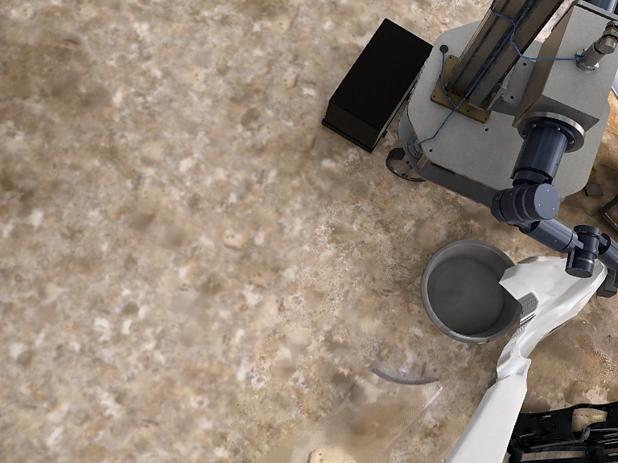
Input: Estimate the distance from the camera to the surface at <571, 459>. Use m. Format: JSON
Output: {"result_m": 2.25}
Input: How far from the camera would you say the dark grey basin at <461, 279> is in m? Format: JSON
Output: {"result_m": 2.40}
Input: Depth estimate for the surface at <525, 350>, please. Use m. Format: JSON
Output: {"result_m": 2.28}
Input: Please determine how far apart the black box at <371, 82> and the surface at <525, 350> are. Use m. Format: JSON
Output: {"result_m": 1.04}
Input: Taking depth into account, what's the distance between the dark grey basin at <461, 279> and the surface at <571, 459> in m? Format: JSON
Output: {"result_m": 0.68}
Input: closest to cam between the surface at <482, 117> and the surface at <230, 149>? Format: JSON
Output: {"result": "surface at <482, 117>"}
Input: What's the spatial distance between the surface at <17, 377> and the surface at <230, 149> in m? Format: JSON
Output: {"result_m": 1.03}
